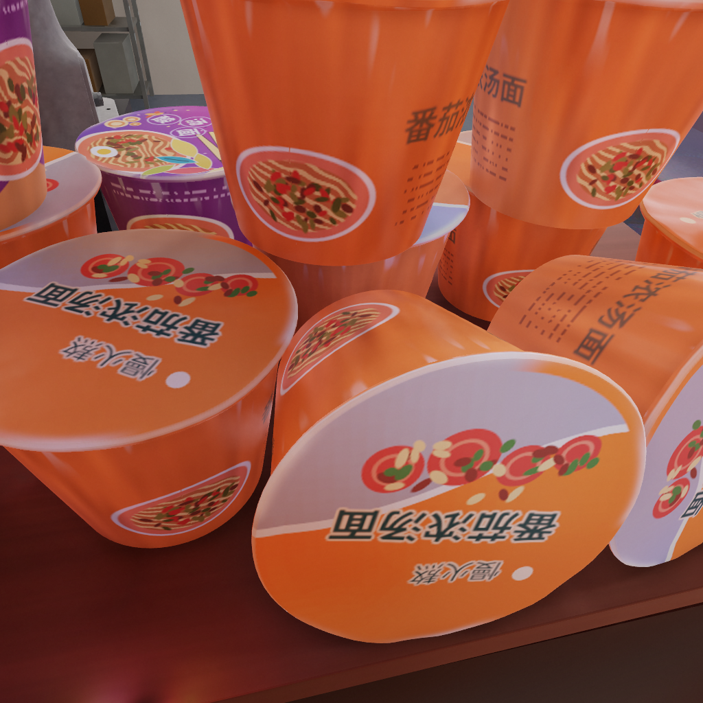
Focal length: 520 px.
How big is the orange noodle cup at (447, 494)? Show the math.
True size ≈ 13.1 cm
Edges: (274, 423), (596, 556)
Apparent size = √((596 − 274)² + (556 − 423)²) = 348 px
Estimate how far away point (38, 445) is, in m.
0.154
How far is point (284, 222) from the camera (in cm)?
22.1
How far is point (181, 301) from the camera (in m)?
0.212
